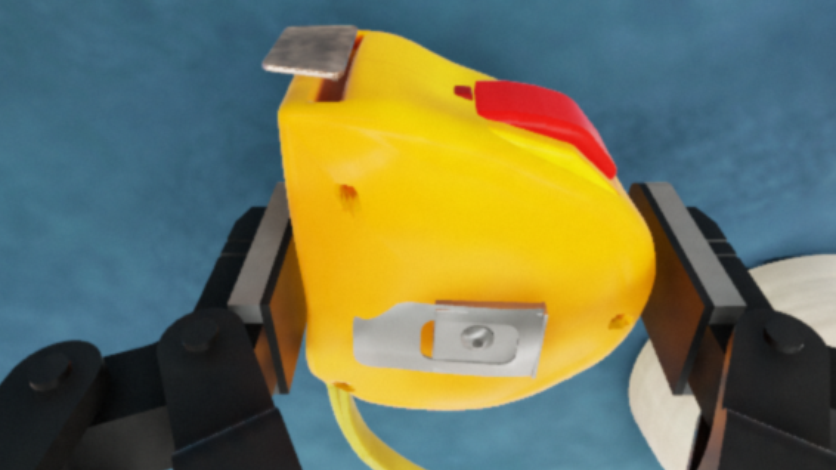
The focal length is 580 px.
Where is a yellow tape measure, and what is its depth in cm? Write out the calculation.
Location: (418, 251)
Endpoints: (303, 282), (648, 230)
Size in the image = √((648 - 303)² + (282 - 230)²) = 349 px
True size ≈ 5.8 cm
Distance = focal length × true size / size in the image = 580 × 5.8 / 349 = 9.6 cm
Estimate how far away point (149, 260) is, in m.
0.19
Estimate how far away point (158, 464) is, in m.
0.09
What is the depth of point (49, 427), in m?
0.07
